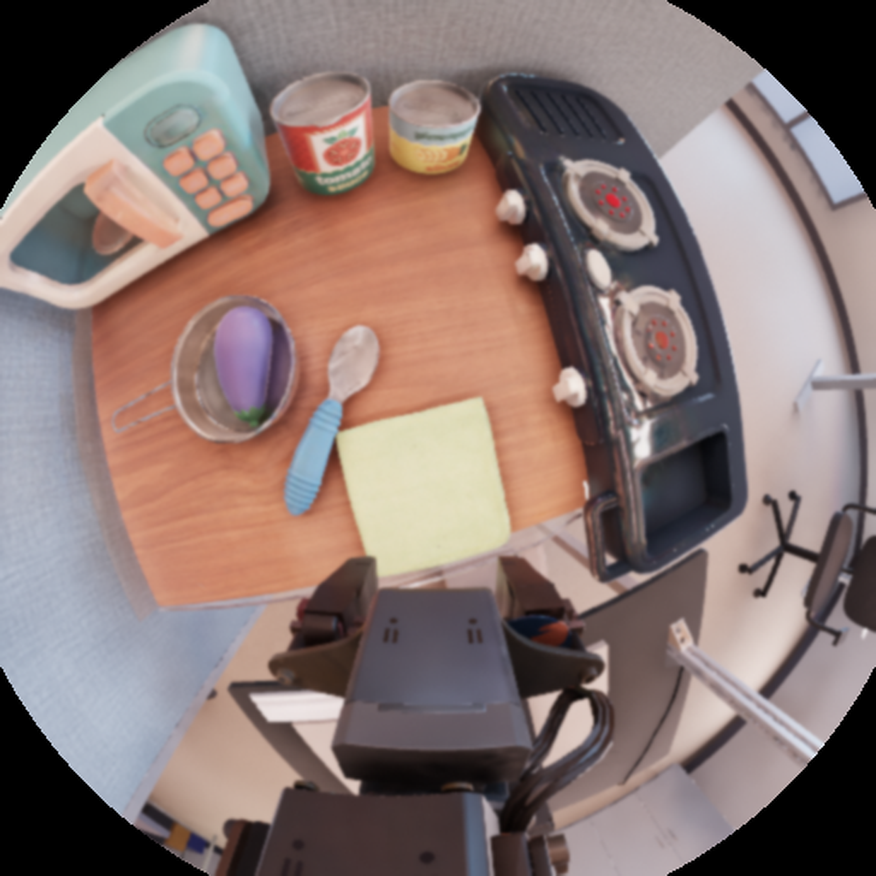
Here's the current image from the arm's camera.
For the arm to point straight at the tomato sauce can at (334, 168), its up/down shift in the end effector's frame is 0.240 metres up.
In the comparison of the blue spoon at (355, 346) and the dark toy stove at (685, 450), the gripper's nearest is the blue spoon.
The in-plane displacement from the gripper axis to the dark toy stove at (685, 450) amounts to 0.214 metres to the right and 0.033 metres up.
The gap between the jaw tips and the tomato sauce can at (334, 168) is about 0.261 metres.
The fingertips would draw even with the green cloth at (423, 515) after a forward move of 0.083 metres.
